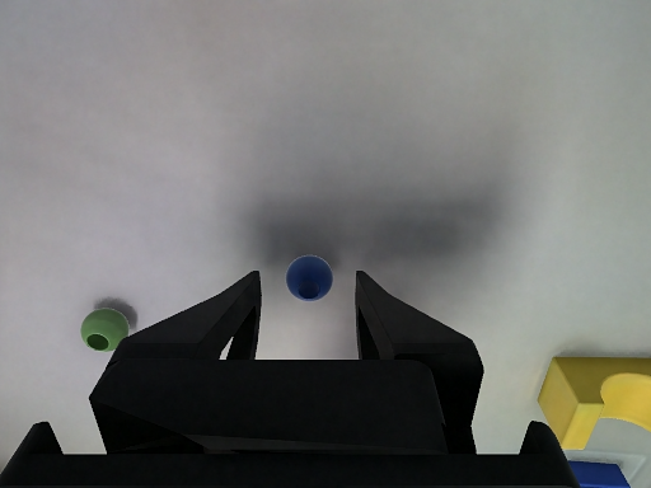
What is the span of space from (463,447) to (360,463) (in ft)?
0.124

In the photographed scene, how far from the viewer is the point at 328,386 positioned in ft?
0.315

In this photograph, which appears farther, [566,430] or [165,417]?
[566,430]

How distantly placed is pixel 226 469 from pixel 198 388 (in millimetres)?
21

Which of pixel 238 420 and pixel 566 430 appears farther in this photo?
pixel 566 430

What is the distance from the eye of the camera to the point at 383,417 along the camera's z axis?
0.290ft

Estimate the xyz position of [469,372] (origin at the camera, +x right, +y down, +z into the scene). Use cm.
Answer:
(3.2, 2.9, 10.5)

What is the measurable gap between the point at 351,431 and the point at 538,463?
32 millimetres

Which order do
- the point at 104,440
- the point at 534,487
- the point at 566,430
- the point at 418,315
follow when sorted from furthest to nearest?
the point at 566,430 > the point at 418,315 > the point at 104,440 > the point at 534,487

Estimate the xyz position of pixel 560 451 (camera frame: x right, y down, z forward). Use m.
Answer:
(0.042, 0.037, 0.084)

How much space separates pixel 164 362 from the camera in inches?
3.92

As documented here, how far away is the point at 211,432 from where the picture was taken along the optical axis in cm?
9.0

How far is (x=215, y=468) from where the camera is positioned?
0.263 ft

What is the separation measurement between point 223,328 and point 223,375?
2.7cm

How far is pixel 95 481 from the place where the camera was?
0.256ft

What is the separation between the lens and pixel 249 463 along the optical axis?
0.081 metres

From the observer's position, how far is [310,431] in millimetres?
87
